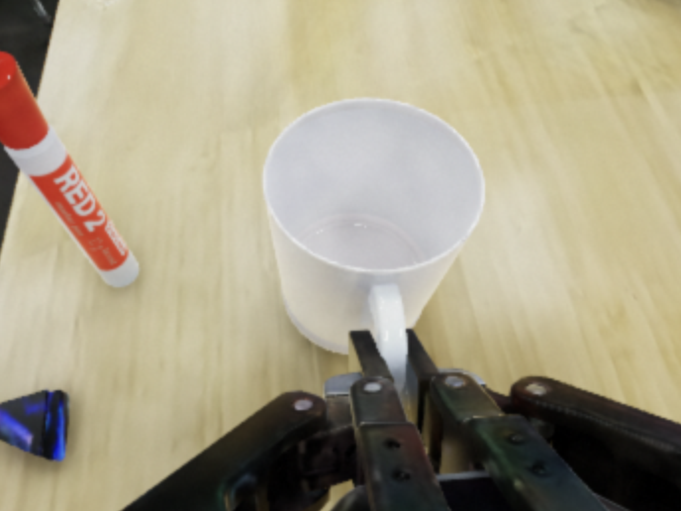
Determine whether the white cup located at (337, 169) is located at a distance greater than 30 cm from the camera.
no
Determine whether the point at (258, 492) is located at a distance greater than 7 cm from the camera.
yes
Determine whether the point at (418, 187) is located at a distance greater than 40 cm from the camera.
no
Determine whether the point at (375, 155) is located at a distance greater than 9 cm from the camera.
yes
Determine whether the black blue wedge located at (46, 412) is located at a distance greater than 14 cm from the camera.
yes
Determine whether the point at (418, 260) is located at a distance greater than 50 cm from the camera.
no
